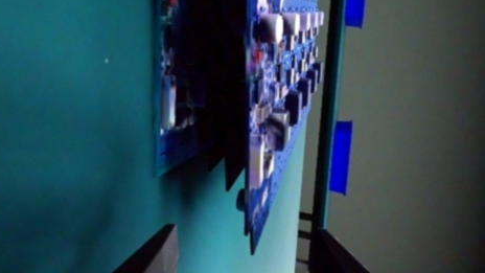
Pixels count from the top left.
Is the circuit board seen at (x=292, y=81) further left than the gripper is? (Y/N)
N

would 0.12 m of forward travel leave the gripper short of the circuit board seen at (x=292, y=81)
(Y/N)
N

Compute the distance from the fingertips to the point at (x=131, y=120).
Approximately 0.058 m.

How far ahead of your fingertips is the point at (x=120, y=145), counting only the way the gripper faces?
Approx. 0.019 m.

For a straight-on approach to the point at (x=120, y=145), what lateral and vertical repositioning does the gripper need first?
Jog 0.044 m left and 0.023 m up.

